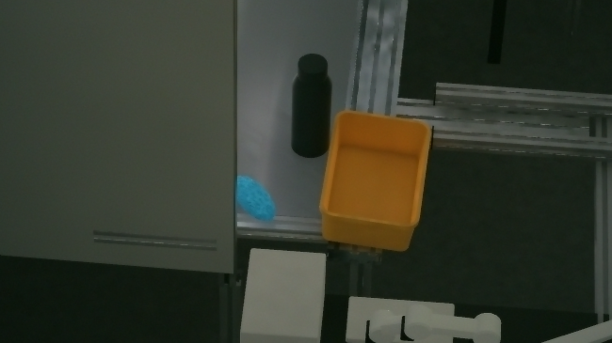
How much jaw opening does the dark flask at column 308, row 92 require?
Approximately 0.07 m.
In the real world, how wide is the orange tub at column 379, row 207?
I'd put it at 0.16 m.
